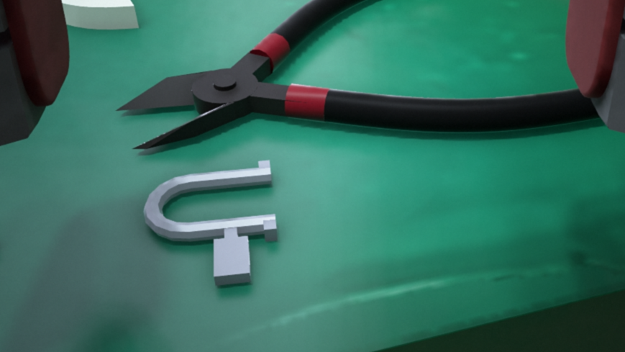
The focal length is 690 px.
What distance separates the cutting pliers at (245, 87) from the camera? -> 20.9 cm
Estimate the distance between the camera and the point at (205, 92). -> 20.7 cm
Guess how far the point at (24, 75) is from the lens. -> 11.6 cm
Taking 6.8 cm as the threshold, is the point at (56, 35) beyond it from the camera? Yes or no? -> yes
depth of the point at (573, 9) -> 13.4 cm
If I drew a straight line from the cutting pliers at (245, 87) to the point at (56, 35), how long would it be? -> 8.1 cm
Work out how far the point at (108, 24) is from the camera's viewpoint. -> 25.7 cm
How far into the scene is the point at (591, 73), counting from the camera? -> 11.7 cm
